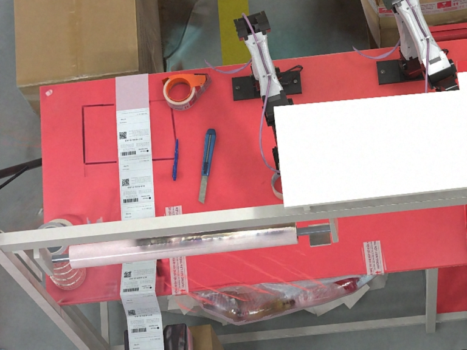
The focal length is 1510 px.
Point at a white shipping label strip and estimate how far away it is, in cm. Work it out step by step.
Pixel: (132, 124)
Endpoints: (117, 133), (150, 131)
Span in the image = √((150 - 117)² + (133 - 131)²) = 33 px
True span ≈ 10.0 cm
Distance = focal length × true span / span in the image = 1510 × 10.0 / 33 = 457.6 cm
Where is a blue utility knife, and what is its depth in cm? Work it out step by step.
Pixel: (210, 135)
Endpoints: (203, 203), (211, 128)
Span in the image = √((211 - 203)² + (203 - 128)²) = 75 px
True span ≈ 23.4 cm
Distance = focal length × true span / span in the image = 1510 × 23.4 / 75 = 471.1 cm
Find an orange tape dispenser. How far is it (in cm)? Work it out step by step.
Pixel: (194, 96)
Endpoints: (163, 92), (204, 91)
Span in the image = √((204 - 163)² + (92 - 91)²) = 41 px
True span ≈ 12.7 cm
Distance = focal length × true span / span in the image = 1510 × 12.7 / 41 = 467.7 cm
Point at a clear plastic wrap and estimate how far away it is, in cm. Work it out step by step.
Pixel: (261, 310)
Endpoints: (215, 315), (368, 282)
Span in the image = √((368 - 215)² + (315 - 282)²) = 157 px
True span ≈ 45.1 cm
Distance = focal length × true span / span in the image = 1510 × 45.1 / 157 = 433.8 cm
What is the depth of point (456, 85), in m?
4.080
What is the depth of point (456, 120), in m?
3.607
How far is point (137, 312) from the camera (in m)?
4.395
